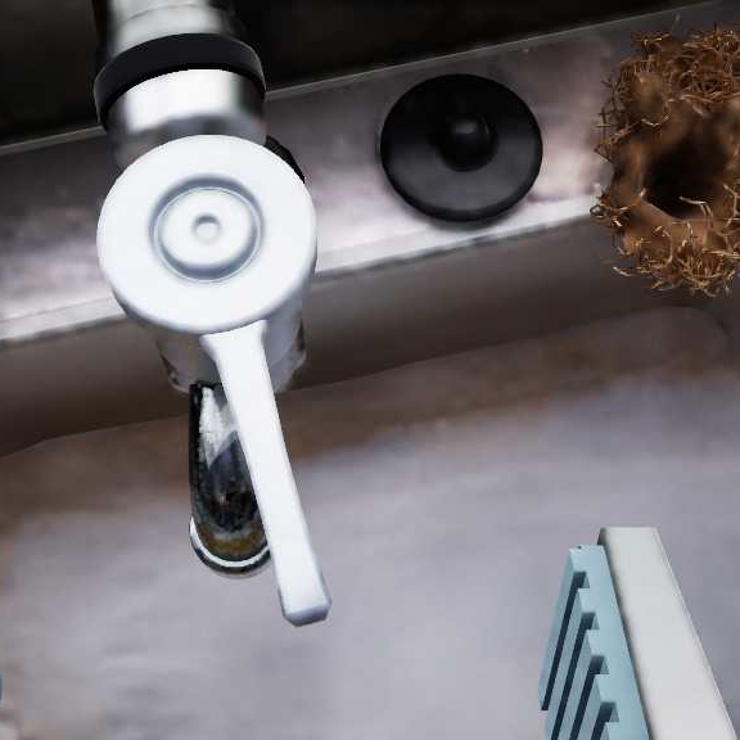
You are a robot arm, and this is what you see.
The black sink stopper at (x=452, y=134) less wide than 20 millimetres? no
In this picture, how far from the camera is the brown scourer at (x=717, y=99)? [mm] 324 millimetres
Of the two, the black sink stopper at (x=452, y=134) and the white tap lever at (x=195, y=271), which is closest to the camera? the white tap lever
